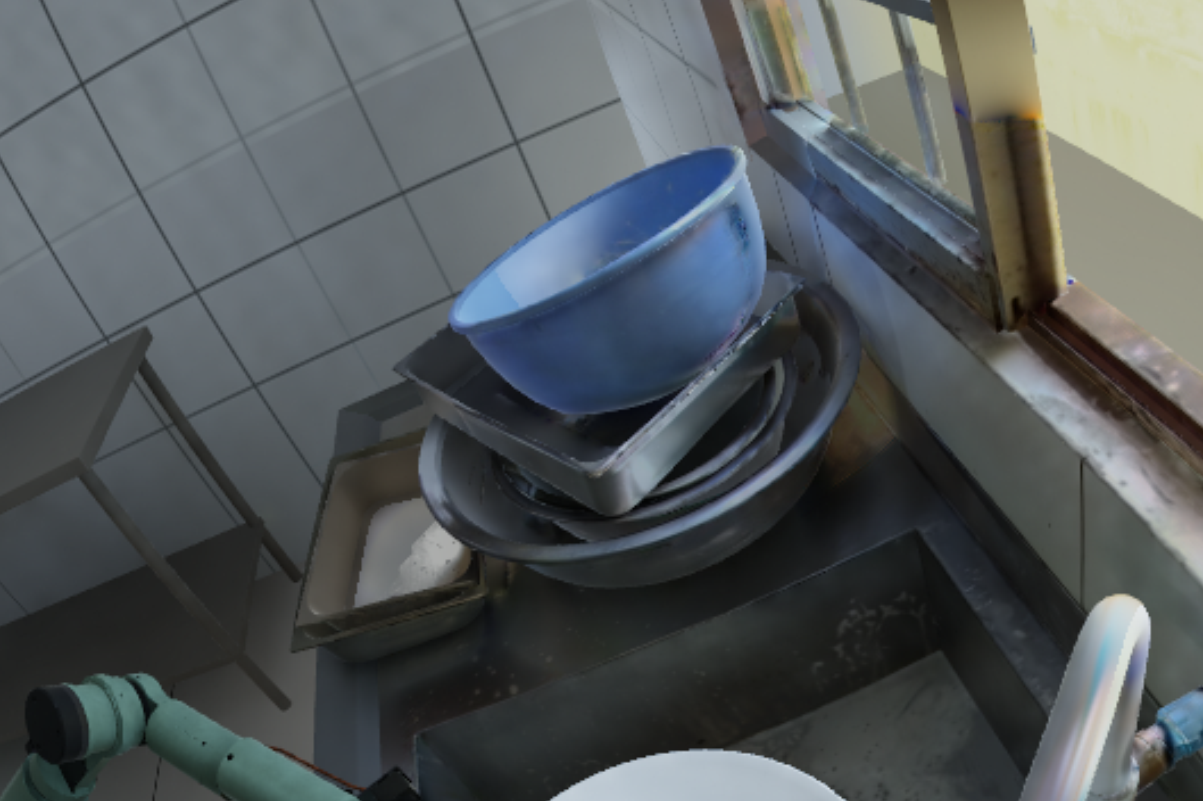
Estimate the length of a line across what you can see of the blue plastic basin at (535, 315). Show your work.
Physical span ~ 25.9 cm
Edges: (497, 370), (759, 221)
Span in the image = sqrt((759 - 497)**2 + (370 - 221)**2) = 301 px
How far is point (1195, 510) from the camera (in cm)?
45.5
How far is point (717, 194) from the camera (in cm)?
75.3
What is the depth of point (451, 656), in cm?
85.7
